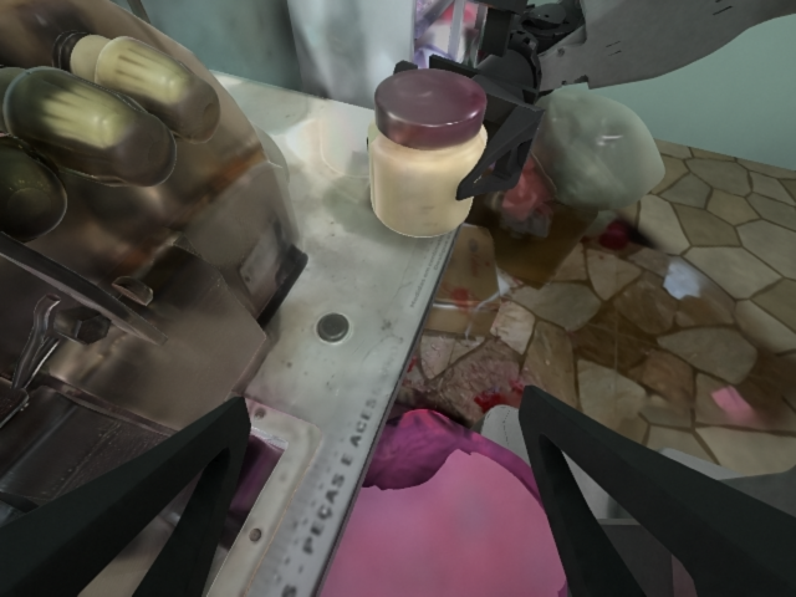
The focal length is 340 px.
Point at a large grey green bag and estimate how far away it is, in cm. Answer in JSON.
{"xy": [583, 126], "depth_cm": 82.8}
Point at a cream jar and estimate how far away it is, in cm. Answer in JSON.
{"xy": [407, 207], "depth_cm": 26.9}
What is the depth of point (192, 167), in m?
0.182
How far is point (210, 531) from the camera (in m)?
0.087
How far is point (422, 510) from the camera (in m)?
0.302
